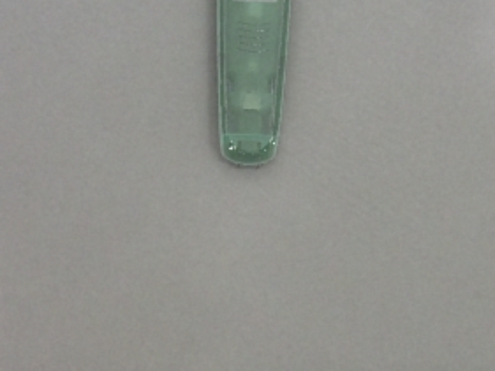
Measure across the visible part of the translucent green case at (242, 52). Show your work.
True size ≈ 2.6 cm
Endpoints: (217, 52), (287, 52)
Size in the image = 287 - 217 = 70 px
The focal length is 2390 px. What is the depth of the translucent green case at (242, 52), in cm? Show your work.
Distance = focal length × true size / size in the image = 2390 × 2.6 / 70 = 88.8 cm
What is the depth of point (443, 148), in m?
0.887
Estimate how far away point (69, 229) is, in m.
0.851
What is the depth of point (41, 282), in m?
0.838
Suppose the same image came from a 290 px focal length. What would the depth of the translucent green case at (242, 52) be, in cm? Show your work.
Distance = focal length × true size / size in the image = 290 × 2.6 / 70 = 10.8 cm
